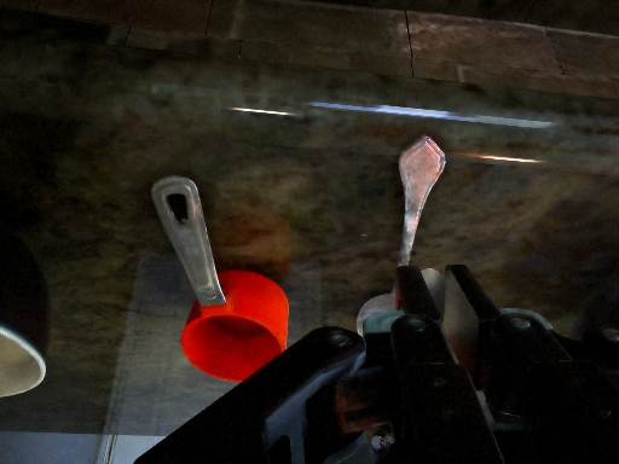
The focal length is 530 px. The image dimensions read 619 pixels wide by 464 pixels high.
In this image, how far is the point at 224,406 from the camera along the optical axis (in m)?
0.10

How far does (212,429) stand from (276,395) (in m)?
0.01

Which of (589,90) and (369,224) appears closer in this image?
(369,224)

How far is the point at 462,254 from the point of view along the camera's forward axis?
0.26 m

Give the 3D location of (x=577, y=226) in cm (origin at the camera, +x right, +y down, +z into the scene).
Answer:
(12.5, -0.3, 24.5)

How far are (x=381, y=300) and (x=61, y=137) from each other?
184mm

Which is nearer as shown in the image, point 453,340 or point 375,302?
point 453,340

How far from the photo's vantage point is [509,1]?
1.095 ft

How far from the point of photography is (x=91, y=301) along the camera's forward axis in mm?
305

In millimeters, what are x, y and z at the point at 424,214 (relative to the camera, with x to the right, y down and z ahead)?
(52, -8, 237)

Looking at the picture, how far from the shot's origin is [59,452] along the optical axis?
48.80 inches

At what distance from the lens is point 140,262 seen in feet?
0.89

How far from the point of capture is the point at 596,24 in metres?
0.35

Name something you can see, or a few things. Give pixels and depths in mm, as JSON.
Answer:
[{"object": "measuring cup", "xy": [218, 344], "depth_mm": 291}, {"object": "silver spoon", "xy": [420, 174], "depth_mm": 208}]

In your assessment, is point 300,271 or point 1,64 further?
point 300,271

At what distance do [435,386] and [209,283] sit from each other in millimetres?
160

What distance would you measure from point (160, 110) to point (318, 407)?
12.4 centimetres

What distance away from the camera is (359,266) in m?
0.27
